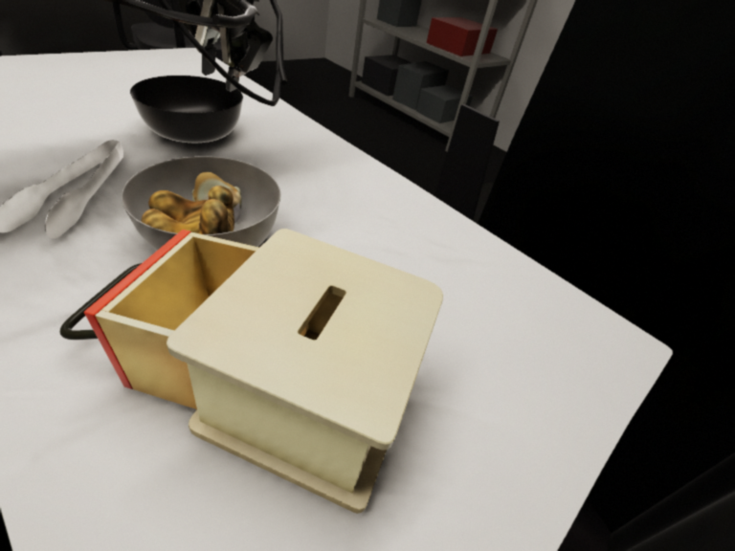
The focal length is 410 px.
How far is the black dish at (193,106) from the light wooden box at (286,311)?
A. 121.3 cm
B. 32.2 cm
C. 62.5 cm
C. 62.5 cm
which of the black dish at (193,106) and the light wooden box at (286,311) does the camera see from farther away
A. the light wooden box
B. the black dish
B. the black dish
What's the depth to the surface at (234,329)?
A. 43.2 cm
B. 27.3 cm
B. 27.3 cm
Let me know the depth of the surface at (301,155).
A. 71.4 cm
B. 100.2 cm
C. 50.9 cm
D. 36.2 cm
A. 71.4 cm
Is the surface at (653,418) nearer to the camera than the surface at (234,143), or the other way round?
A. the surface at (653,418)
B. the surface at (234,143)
B. the surface at (234,143)
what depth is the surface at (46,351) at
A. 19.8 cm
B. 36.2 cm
B. 36.2 cm
